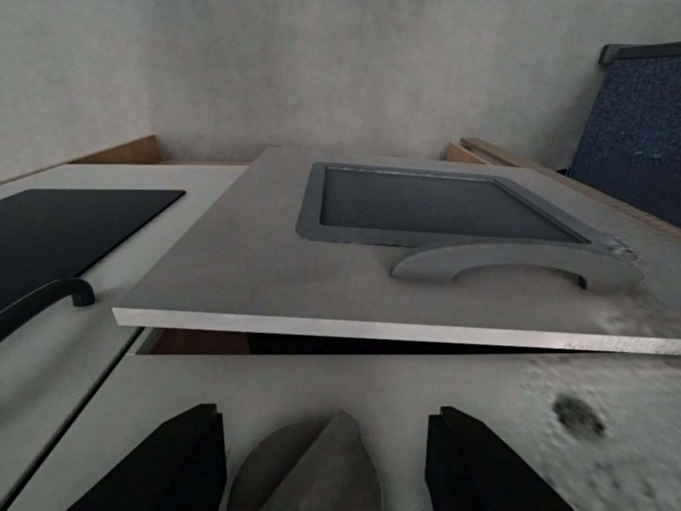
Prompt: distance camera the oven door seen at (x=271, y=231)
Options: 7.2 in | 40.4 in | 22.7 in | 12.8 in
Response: 7.2 in

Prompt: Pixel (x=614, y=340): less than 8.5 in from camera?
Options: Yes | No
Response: Yes

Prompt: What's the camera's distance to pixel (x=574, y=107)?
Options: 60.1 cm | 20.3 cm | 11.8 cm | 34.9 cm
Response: 60.1 cm

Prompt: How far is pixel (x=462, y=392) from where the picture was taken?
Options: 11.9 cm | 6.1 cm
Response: 11.9 cm

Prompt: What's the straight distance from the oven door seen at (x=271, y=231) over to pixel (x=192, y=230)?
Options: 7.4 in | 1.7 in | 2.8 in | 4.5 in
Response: 1.7 in

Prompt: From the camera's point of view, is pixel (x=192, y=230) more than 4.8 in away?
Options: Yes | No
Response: Yes

